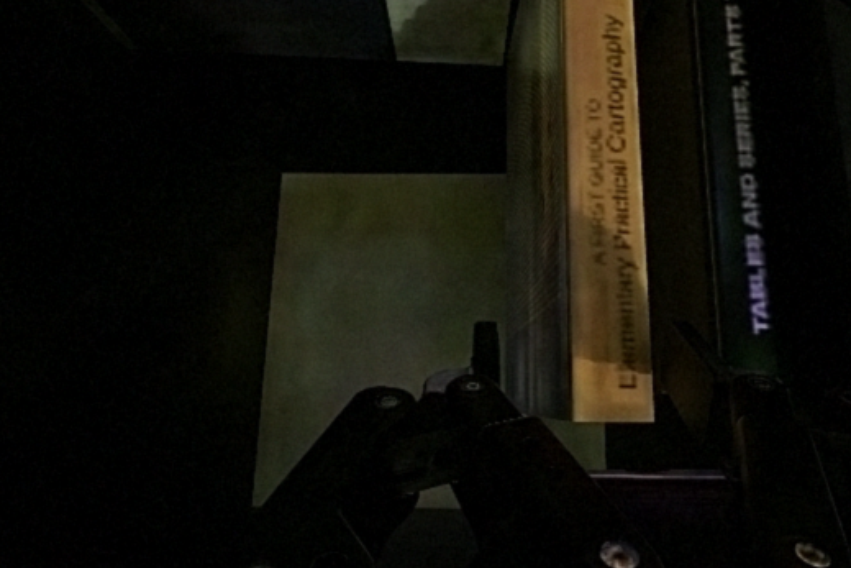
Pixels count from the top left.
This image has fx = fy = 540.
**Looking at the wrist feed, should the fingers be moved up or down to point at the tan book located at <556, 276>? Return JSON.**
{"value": "up"}

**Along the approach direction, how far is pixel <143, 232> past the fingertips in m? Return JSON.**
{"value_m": 0.191}

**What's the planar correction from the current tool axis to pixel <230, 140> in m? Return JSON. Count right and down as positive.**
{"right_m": -0.247, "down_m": -0.038}

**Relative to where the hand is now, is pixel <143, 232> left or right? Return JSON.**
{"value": "left"}

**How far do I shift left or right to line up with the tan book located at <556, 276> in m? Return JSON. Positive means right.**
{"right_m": -0.003}

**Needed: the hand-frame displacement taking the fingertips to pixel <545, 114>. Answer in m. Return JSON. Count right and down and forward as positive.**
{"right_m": -0.003, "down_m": -0.067, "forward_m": 0.084}

